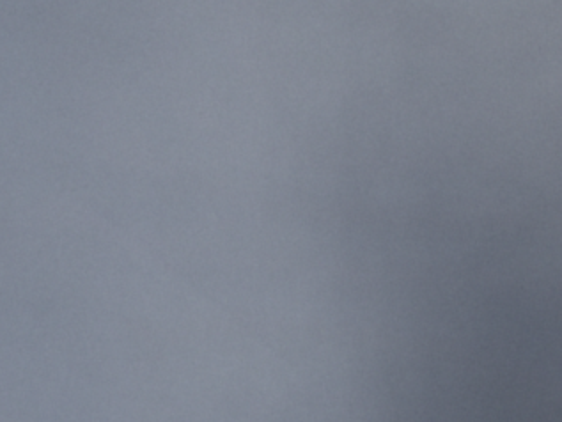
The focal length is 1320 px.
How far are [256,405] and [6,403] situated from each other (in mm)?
52

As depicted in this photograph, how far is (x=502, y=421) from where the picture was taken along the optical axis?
188 millimetres

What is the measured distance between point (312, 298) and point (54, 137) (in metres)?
0.050

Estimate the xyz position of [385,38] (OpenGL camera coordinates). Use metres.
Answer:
(0.014, 0.023, -0.179)

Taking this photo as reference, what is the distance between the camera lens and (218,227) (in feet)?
0.660

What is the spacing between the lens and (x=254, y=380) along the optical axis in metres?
0.207

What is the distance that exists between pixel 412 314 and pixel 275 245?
0.076ft

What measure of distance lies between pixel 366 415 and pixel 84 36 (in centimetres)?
7.2

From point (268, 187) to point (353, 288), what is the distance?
0.019m

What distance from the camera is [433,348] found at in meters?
0.190

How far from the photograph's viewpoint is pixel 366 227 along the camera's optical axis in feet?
0.620

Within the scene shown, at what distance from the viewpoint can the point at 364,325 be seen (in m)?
0.194

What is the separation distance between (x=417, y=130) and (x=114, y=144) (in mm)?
51

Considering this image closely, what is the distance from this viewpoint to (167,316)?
0.692 ft

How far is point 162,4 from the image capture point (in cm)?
19.4

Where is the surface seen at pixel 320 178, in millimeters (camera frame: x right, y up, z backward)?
(6, 5, -190)

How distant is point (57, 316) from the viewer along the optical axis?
0.729 feet

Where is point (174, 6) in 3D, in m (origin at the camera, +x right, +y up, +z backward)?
(-0.016, 0.030, -0.193)
